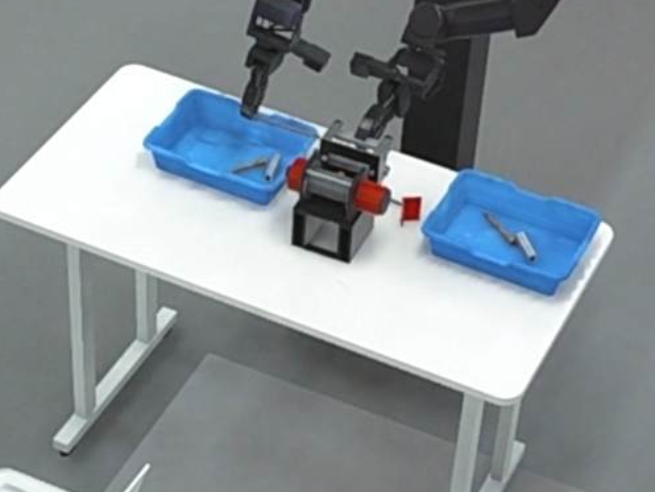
* **the winch at pixel x=320, y=178 distance from lens:** 3.87m
* **the point at x=141, y=383 depth from viewpoint:** 4.70m
* **distance from the blue bin at pixel x=541, y=222 to the winch at pixel x=320, y=178:** 0.50m
* **Euclidean distance the point at x=66, y=136 to the point at x=141, y=383:** 0.76m
